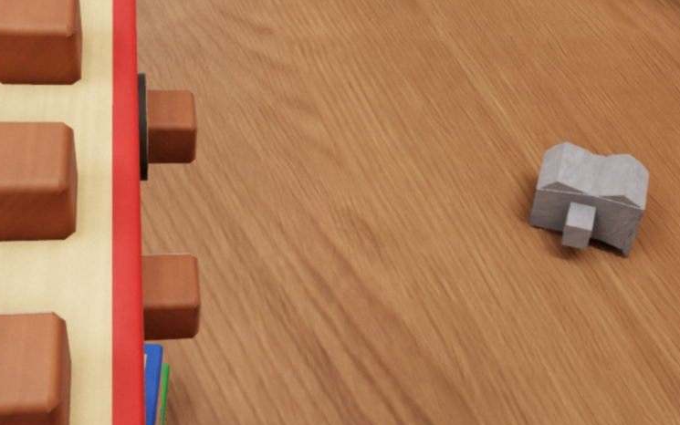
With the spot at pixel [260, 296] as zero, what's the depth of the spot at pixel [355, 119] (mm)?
76 millimetres behind.
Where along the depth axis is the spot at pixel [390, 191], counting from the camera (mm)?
407 millimetres or so.
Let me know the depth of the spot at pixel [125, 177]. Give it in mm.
Maybe 134 millimetres.
